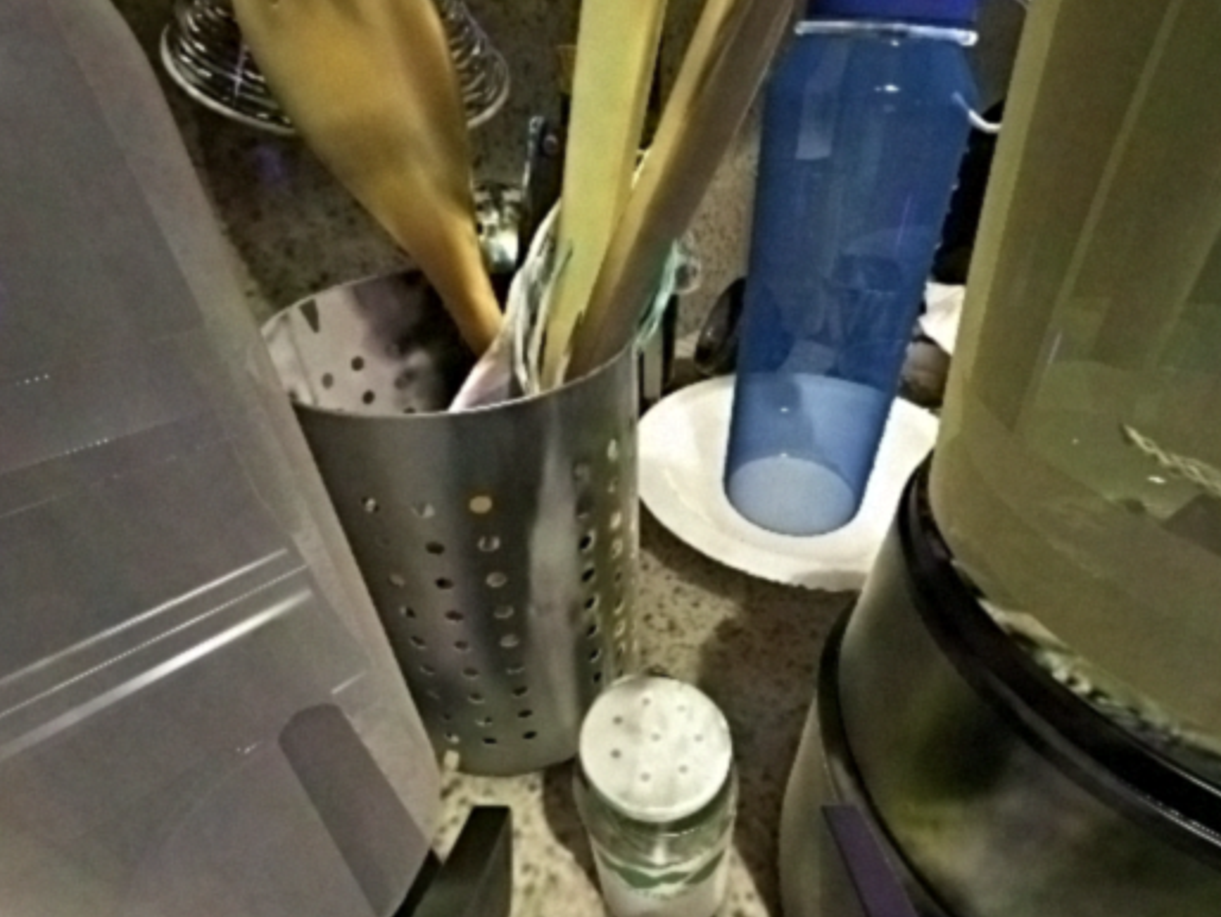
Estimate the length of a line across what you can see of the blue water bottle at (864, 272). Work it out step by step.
True size ≈ 24.8 cm
Opposite edges: (836, 529), (892, 19)
Apparent size = √((892 − 836)² + (529 − 19)²) = 513 px
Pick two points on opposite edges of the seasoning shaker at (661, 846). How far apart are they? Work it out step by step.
True size ≈ 4.0 cm
Opposite edges: (591, 843), (729, 849)
Apparent size = √((729 − 591)² + (849 − 843)²) = 138 px
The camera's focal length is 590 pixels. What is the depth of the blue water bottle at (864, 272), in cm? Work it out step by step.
Distance = focal length × true size ÷ apparent size = 590 × 24.8 ÷ 513 = 28.5 cm
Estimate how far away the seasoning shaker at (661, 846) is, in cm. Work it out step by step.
Distance = focal length × true size ÷ apparent size = 590 × 4.0 ÷ 138 = 17.1 cm
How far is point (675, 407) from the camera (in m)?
0.426
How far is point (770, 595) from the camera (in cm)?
33.6
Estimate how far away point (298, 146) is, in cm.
31.4
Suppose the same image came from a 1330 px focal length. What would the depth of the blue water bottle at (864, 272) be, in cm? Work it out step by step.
Distance = focal length × true size ÷ apparent size = 1330 × 24.8 ÷ 513 = 64.3 cm
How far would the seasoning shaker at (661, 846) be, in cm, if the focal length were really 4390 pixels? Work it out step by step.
Distance = focal length × true size ÷ apparent size = 4390 × 4.0 ÷ 138 = 127.2 cm
